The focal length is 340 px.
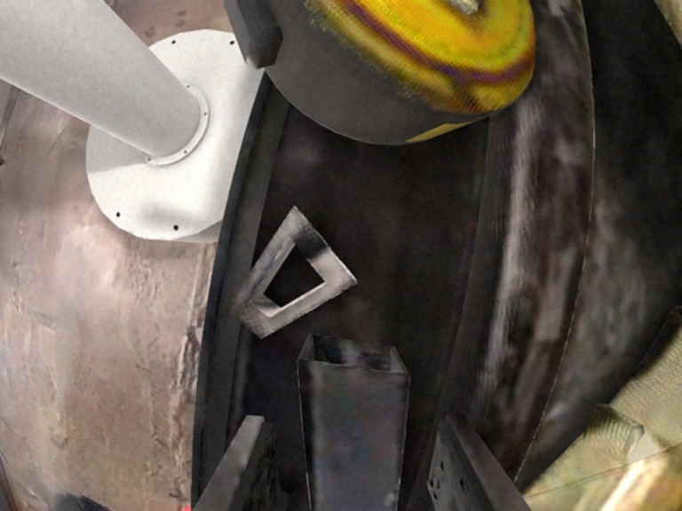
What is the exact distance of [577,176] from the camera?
0.060 m

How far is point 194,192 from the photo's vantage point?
25.04 inches

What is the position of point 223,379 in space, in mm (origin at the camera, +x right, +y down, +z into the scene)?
(-35, 37, 92)

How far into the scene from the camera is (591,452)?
0.215ft

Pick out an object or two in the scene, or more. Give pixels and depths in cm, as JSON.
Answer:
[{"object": "short grey profile offcut", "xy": [370, 450], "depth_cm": 7.4}, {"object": "small silver offcut", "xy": [253, 302], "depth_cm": 8.7}]

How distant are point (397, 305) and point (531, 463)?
0.065 meters

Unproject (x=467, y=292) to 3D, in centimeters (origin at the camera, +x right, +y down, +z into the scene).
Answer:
(3.6, 1.1, 9.2)

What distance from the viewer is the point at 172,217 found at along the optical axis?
637 millimetres

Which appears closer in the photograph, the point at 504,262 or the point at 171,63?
the point at 504,262

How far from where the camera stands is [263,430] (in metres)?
0.065

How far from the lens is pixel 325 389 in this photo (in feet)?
0.244

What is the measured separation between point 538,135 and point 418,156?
4.4 centimetres

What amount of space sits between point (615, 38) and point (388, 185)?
0.342 feet

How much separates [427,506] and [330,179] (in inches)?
4.14

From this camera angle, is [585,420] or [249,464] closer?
[249,464]

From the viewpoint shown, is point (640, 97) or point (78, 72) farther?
point (78, 72)

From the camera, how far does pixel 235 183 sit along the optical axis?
0.078 metres

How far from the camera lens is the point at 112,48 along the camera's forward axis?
0.310 meters
